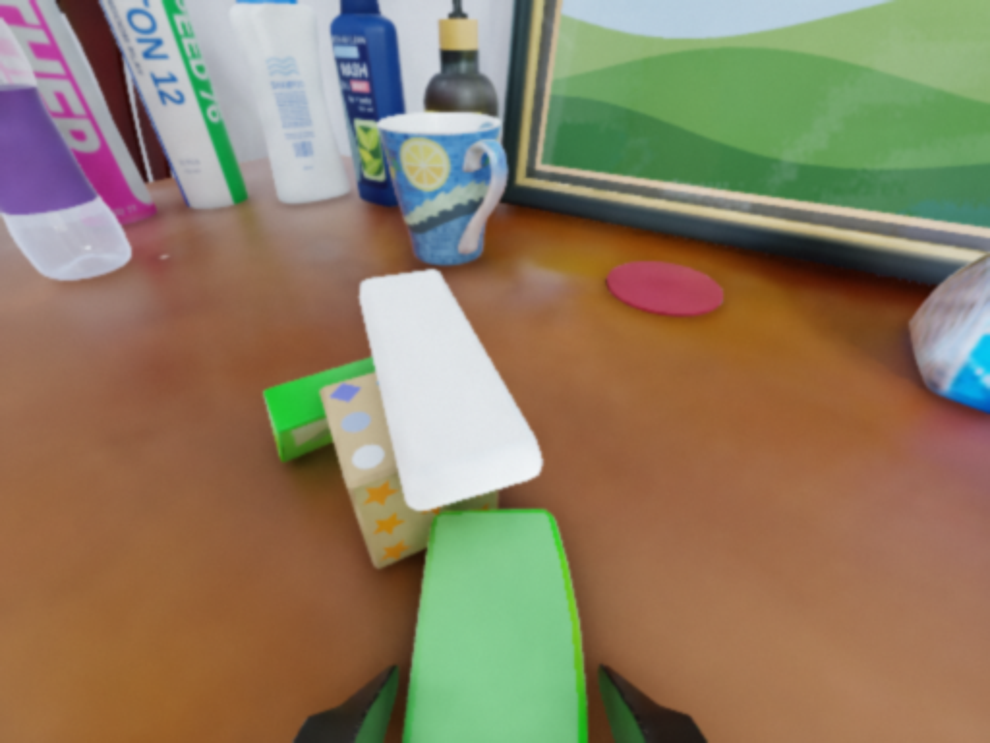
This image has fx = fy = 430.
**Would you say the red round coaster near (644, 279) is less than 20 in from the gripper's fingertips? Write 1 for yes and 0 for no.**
1

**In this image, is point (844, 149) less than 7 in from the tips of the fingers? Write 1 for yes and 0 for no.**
0

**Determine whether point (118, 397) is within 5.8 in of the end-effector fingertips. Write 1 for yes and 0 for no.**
0

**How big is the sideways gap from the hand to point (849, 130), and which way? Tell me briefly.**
Maybe 10.8 in to the right.

